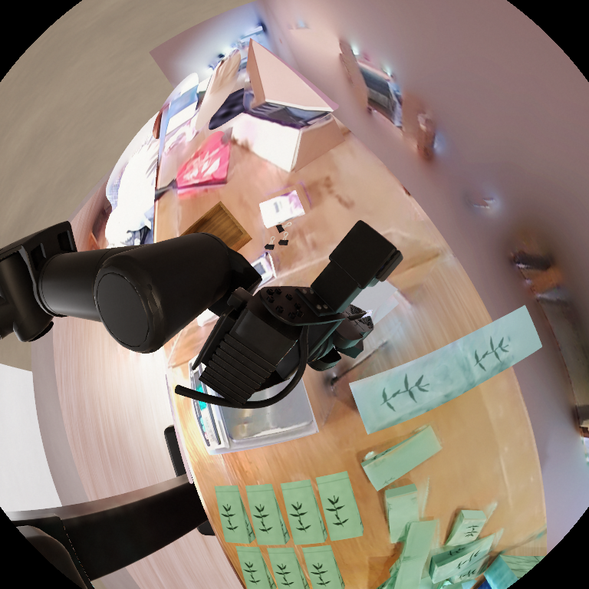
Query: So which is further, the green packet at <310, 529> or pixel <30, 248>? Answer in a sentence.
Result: The green packet at <310, 529> lies farther out.
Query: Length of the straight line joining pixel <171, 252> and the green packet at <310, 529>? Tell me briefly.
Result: ~47.9 centimeters
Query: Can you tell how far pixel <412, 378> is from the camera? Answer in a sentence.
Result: It's roughly 24.3 centimeters from the lens.
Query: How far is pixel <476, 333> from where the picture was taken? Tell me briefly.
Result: Around 23.8 centimeters.
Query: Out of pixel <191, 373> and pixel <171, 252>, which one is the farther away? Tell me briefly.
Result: Pixel <191, 373>, by depth.
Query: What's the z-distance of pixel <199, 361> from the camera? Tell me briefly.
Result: 17.7 centimeters from the camera.
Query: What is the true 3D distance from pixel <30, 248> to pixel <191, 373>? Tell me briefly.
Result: ~37.5 centimeters
